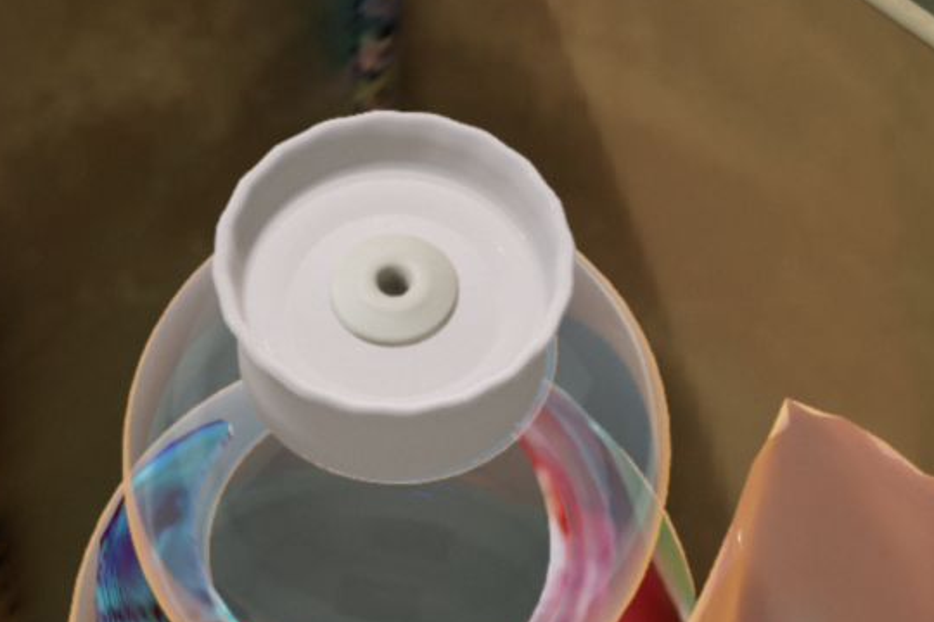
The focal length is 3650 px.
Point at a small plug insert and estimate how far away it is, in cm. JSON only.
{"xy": [402, 279], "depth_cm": 48.2}
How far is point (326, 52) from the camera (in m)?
0.564
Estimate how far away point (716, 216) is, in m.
0.547
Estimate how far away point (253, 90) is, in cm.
55.6
